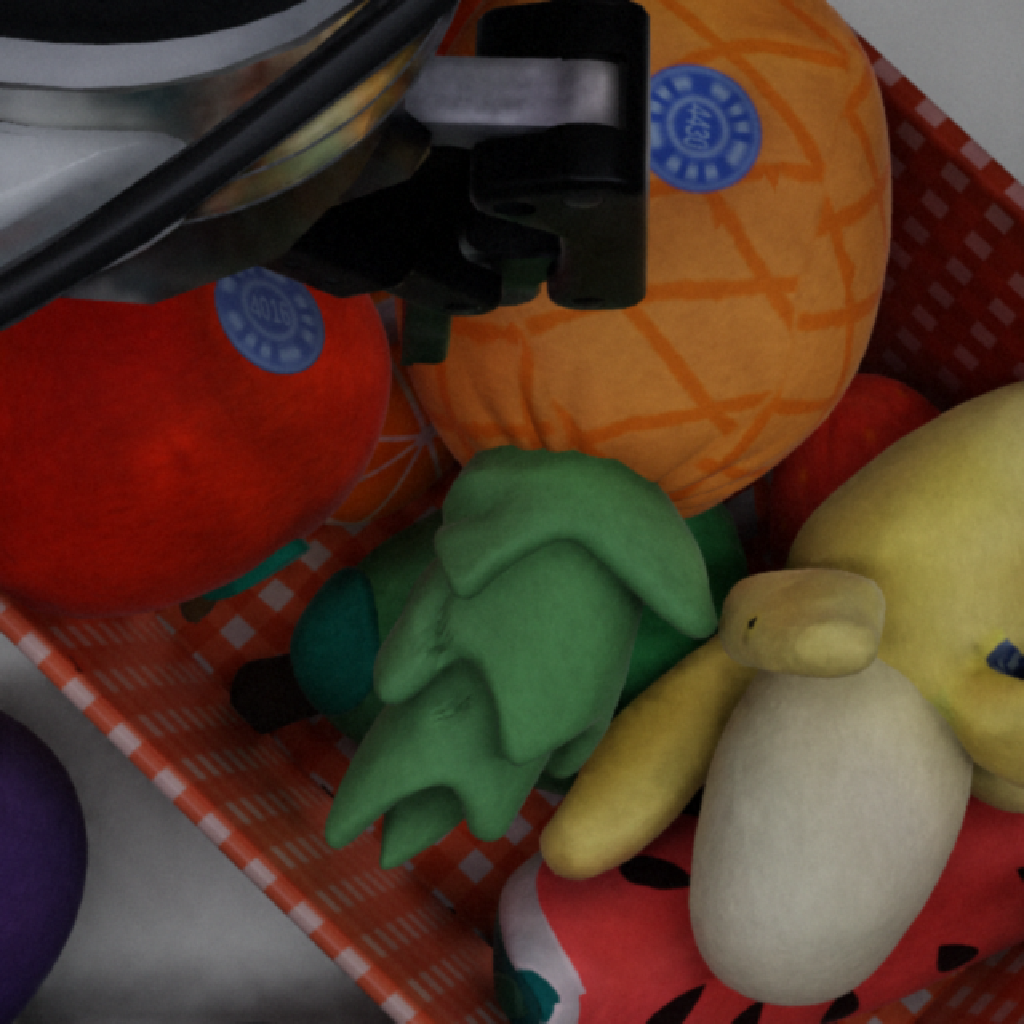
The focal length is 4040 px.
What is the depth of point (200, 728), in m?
0.705
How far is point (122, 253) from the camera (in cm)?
39.2
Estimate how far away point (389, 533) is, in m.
0.768
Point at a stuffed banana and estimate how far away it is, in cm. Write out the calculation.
Pixel: (837, 685)
Edges: (739, 580), (969, 797)
Size in the image = √((969 - 739)² + (797 - 580)²) = 316 px
Actual size ≈ 5.5 cm
Depth = focal length · actual size / size in the image = 4040 · 5.5 / 316 = 70.3 cm
